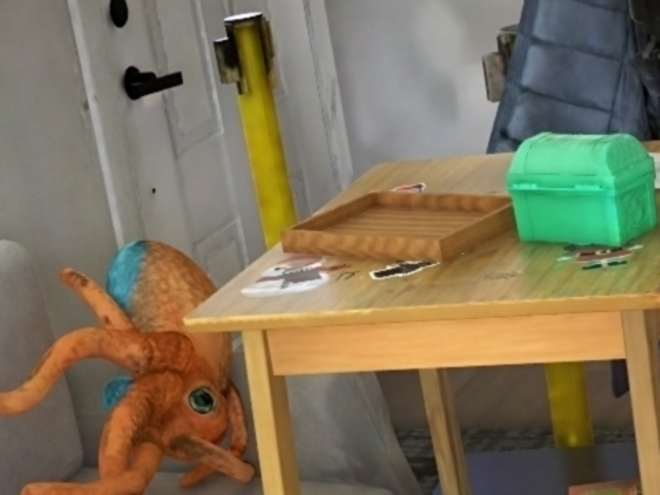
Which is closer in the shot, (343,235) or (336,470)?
(343,235)

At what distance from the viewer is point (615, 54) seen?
2.933m

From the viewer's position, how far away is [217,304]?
232.4 centimetres

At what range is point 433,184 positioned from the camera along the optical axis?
266.8 cm

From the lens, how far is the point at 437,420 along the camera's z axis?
283.3 centimetres

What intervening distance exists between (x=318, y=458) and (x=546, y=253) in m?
1.179

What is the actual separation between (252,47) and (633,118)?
111.5cm

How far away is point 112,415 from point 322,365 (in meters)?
0.924

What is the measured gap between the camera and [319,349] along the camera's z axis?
2307 mm

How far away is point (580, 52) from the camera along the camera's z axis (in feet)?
9.631

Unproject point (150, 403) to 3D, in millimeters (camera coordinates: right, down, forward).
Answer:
(-258, 224, 3208)

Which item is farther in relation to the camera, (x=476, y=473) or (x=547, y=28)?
(x=476, y=473)

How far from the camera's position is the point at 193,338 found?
3.364m

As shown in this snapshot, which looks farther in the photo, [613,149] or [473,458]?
[473,458]

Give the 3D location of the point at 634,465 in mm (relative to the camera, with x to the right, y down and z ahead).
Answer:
(429, 307, 3139)

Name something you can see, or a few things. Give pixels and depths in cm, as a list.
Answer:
- yellow barrier post (252, 54): 388.8 cm
- green toy chest (545, 182): 231.2 cm
- wooden tray wall (373, 239): 238.4 cm

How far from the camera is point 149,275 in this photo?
3424 mm

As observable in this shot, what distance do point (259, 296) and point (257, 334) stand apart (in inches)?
1.65
